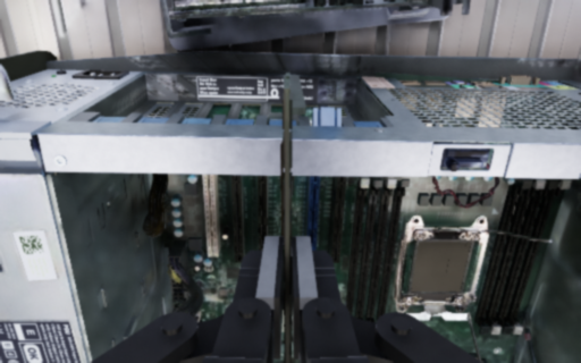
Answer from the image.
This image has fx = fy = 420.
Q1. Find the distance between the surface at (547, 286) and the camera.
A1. about 0.381 m

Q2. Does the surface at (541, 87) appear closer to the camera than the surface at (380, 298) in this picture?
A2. yes

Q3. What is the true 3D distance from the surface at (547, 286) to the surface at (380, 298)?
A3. about 0.149 m

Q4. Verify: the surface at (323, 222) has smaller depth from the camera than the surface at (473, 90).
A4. no

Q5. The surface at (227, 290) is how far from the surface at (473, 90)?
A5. about 0.260 m

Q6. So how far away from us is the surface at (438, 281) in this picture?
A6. about 0.384 m

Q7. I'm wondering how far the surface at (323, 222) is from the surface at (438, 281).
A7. about 0.122 m

